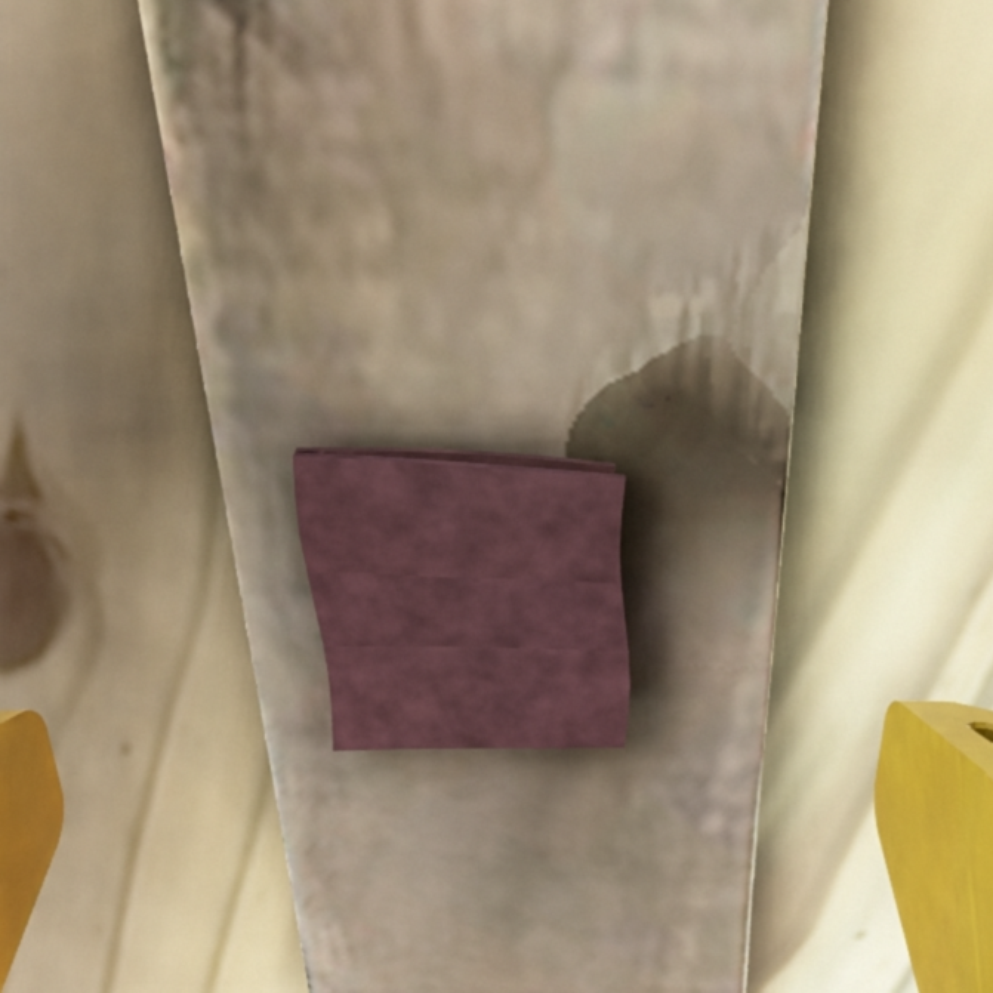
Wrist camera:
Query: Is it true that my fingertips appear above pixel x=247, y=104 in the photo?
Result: Nope
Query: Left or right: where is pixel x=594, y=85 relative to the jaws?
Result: Right
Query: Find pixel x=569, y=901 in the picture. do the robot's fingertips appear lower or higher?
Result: Higher
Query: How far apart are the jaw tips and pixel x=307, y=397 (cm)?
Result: 4.8 centimeters
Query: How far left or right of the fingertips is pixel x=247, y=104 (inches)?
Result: Left: 1.0 inches
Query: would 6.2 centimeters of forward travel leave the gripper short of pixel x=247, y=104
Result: Nope
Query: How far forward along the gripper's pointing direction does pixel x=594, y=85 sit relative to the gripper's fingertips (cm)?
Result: 3.4 centimeters
